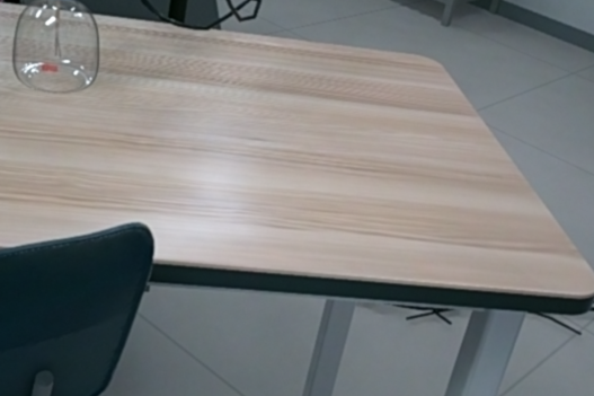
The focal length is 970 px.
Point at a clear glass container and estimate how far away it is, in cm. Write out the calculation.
Location: (58, 25)
Endpoints: (13, 43), (98, 43)
Span in the image = 98 − 13 = 85 px
Real span ≈ 9.2 cm
Depth = focal length × real span ÷ span in the image = 970 × 9.2 ÷ 85 = 105.0 cm
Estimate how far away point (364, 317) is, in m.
2.08
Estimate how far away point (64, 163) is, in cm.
98.2
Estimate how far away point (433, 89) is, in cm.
134.3
